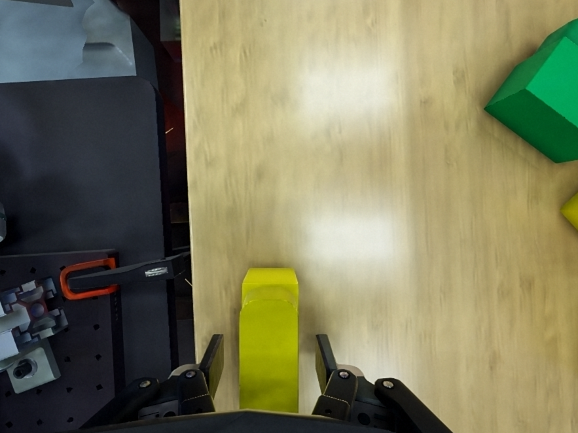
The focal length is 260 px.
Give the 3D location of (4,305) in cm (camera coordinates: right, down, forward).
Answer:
(-19.6, 6.1, 17.3)

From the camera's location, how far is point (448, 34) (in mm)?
185

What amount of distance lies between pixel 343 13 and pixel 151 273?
9.08 inches

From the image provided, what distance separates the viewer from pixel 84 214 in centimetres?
23.0

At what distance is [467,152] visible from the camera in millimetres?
188

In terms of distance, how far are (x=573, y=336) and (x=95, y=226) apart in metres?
0.38

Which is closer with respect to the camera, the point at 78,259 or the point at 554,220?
the point at 554,220

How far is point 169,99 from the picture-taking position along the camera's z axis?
906mm

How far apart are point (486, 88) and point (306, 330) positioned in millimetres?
210

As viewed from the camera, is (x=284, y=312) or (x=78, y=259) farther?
(x=78, y=259)

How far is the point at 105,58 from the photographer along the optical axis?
2.438 ft

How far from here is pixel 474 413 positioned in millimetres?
193

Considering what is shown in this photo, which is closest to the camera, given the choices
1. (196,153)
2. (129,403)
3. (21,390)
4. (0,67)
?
(129,403)

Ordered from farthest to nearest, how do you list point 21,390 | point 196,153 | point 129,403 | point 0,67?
point 0,67
point 21,390
point 196,153
point 129,403

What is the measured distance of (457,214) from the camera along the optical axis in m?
0.19

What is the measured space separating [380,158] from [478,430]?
0.20m

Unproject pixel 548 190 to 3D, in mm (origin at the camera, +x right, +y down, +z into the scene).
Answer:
(180, -19, 191)

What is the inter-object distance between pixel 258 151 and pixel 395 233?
0.366 feet

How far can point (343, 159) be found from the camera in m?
0.18

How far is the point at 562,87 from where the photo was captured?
0.16 meters

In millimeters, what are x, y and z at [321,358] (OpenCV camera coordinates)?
(17, 78, 148)

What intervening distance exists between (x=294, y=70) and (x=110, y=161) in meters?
0.18

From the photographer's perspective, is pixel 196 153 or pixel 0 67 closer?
pixel 196 153
